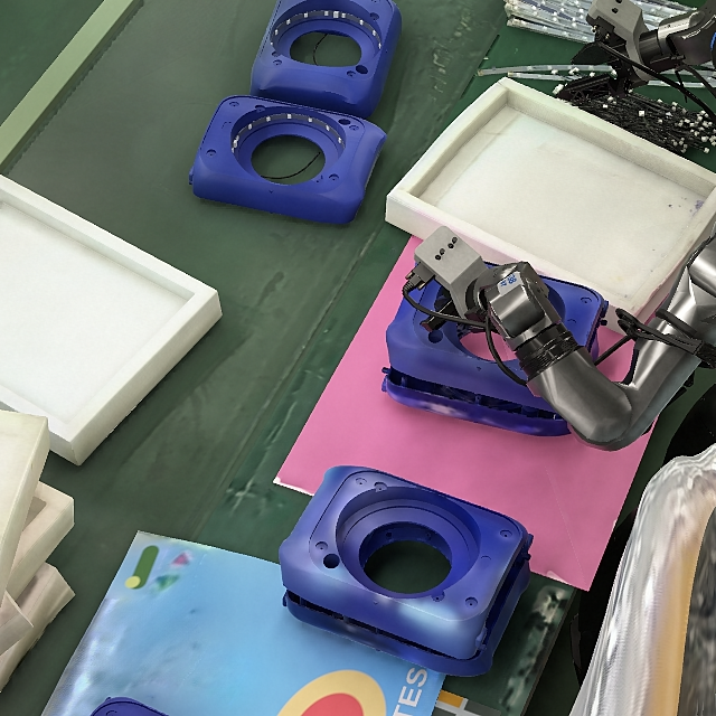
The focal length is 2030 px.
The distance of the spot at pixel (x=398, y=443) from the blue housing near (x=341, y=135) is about 50 cm.
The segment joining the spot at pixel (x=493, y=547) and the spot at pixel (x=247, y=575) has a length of 28 cm.
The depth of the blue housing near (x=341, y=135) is 262 cm.
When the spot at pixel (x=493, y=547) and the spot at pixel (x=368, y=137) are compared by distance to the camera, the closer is the spot at pixel (x=493, y=547).
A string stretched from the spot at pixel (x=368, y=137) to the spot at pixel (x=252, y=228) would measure 19 cm.
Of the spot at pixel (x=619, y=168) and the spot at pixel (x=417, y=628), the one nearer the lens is the spot at pixel (x=417, y=628).
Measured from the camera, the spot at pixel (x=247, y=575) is 217 cm away.
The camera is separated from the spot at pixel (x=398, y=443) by 230 cm.
